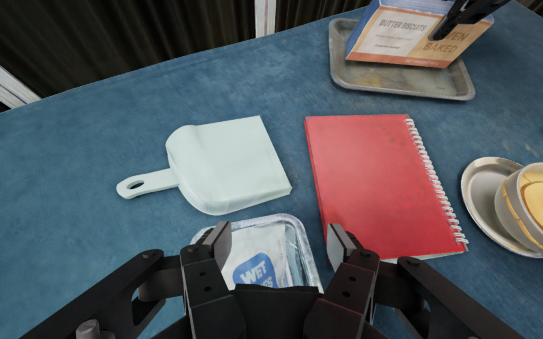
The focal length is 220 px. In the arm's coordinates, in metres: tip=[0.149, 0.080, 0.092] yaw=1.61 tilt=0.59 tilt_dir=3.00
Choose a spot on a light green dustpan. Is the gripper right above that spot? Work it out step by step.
Light green dustpan: pixel (231, 183)
Spot straight below the gripper: (269, 248)
Gap right in the image ≈ -0.048 m
Gap up in the image ≈ 0.075 m
Image right, in the arm's axes = (cos(yaw), sin(yaw)) = (cos(1.61), sin(1.61)) = (-0.039, 0.999)
Image up, in the arm's axes = (-sin(yaw), cos(yaw)) = (-0.999, -0.039)
Move = gap right * image right + gap up * image up = -0.048 * (-0.039, 0.999) + 0.075 * (-0.999, -0.039) = (-0.073, -0.051) m
Target = tip + move = (0.149, 0.080) + (-0.073, -0.051) = (0.076, 0.029) m
Distance to move = sqrt((-0.073)^2 + (-0.051)^2) = 0.089 m
Lined up (within 0.02 m)? 0.089 >= 0.02, so no
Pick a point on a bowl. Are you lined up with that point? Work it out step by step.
Bowl: pixel (524, 215)
Spot straight below the gripper: (269, 248)
Gap right in the image ≈ 0.284 m
Gap up in the image ≈ 0.043 m
Image right, in the arm's axes = (cos(yaw), sin(yaw)) = (cos(1.61), sin(1.61)) = (-0.039, 0.999)
Image up, in the arm's axes = (-sin(yaw), cos(yaw)) = (-0.999, -0.039)
Move = gap right * image right + gap up * image up = 0.284 * (-0.039, 0.999) + 0.043 * (-0.999, -0.039) = (-0.054, 0.282) m
Target = tip + move = (0.149, 0.080) + (-0.054, 0.282) = (0.095, 0.362) m
Distance to move = sqrt((-0.054)^2 + 0.282^2) = 0.287 m
Lined up (within 0.02 m)? 0.287 >= 0.02, so no
